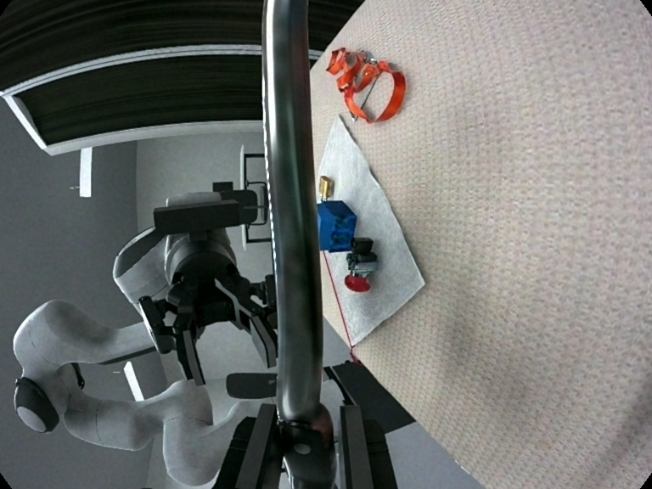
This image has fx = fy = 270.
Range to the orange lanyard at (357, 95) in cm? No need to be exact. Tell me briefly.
It's roughly 38 cm from the lens.
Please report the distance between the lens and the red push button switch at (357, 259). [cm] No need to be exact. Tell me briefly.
Around 35 cm.
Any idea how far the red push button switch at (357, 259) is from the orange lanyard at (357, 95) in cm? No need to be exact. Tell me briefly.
25 cm
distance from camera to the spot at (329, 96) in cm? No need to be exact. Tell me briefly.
Close to 49 cm.
